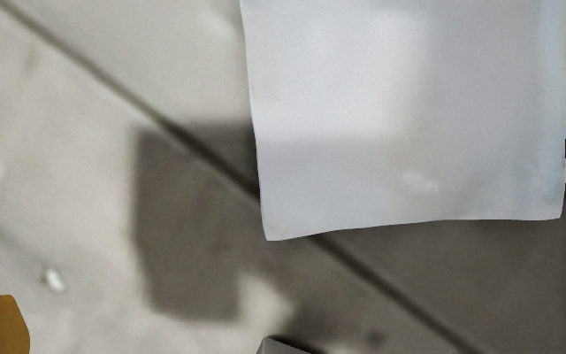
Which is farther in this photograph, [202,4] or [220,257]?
[220,257]

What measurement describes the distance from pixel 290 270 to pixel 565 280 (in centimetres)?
8.4

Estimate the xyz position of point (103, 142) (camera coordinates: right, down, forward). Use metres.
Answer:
(-0.052, -0.010, 0.173)

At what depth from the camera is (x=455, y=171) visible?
16.8cm

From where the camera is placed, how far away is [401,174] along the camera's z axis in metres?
0.169

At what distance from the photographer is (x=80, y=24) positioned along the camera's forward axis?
6.44 inches

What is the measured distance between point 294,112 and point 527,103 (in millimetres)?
61

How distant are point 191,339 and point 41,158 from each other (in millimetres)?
72

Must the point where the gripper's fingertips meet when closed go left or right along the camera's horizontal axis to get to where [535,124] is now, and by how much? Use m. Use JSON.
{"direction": "right", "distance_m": 0.062}

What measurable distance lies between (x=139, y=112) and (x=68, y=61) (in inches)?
0.92

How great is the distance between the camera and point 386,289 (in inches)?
7.29

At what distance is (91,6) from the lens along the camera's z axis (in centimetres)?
16.2

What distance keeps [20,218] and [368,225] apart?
0.103 metres

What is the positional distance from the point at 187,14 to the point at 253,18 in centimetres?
2.2

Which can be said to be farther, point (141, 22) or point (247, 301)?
point (247, 301)

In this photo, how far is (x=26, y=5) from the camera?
6.39 inches

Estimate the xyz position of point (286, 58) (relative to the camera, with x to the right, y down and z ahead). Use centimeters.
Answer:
(0.1, -3.1, 15.6)

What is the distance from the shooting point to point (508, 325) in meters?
0.188

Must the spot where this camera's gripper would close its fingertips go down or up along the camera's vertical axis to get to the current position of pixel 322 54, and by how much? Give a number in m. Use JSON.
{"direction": "up", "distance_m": 0.054}

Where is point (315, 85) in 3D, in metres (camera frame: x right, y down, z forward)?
(0.009, -0.024, 0.160)

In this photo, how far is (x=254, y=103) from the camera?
0.157 meters

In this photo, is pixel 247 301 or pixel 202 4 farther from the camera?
pixel 247 301

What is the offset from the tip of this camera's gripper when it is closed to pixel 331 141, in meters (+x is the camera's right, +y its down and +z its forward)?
(0.009, -0.032, 0.067)

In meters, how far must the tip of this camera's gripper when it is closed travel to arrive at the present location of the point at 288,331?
0.096

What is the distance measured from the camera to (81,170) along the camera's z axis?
0.575 ft
